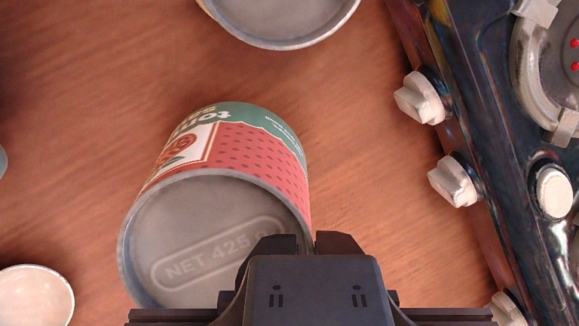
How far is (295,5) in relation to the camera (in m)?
0.233

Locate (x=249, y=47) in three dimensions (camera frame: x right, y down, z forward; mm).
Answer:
(-18, -53, 283)

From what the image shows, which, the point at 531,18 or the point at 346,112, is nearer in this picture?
the point at 531,18

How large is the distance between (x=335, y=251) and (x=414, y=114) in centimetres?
11.4

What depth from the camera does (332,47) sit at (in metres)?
0.293

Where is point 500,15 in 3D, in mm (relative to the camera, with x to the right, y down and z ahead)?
(88, -62, 260)

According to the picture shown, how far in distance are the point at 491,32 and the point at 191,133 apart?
13.4cm

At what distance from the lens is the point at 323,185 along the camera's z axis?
1.030 feet

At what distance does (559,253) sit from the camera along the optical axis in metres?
0.310

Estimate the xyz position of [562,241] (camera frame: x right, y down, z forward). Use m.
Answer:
(0.135, 0.039, 0.308)

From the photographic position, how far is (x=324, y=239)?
0.642 ft

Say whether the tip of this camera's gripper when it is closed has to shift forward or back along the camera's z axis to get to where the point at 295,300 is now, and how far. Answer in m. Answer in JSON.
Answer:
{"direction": "back", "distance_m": 0.088}

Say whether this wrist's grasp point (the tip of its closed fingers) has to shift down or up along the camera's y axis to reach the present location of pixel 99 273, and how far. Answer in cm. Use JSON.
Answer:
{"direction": "down", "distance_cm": 2.3}

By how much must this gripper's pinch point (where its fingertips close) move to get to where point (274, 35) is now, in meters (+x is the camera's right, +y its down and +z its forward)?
(-0.011, -0.079, 0.026)

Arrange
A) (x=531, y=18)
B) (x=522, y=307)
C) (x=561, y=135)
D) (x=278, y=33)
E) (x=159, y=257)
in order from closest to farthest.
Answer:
(x=159, y=257), (x=278, y=33), (x=531, y=18), (x=561, y=135), (x=522, y=307)

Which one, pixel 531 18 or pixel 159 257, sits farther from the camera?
pixel 531 18

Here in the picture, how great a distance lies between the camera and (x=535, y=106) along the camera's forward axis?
0.272 m

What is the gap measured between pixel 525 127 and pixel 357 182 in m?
0.085

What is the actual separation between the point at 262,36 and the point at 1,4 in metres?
0.111

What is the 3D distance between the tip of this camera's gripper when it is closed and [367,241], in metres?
0.128

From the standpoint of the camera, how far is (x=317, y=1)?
23.4cm

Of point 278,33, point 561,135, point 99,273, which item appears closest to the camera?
point 278,33

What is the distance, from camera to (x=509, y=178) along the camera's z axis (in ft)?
0.935

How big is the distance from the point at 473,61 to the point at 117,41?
0.501 feet

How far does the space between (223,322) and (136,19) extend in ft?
0.553

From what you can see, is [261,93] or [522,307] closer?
[261,93]

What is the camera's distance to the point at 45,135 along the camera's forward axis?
0.899 feet
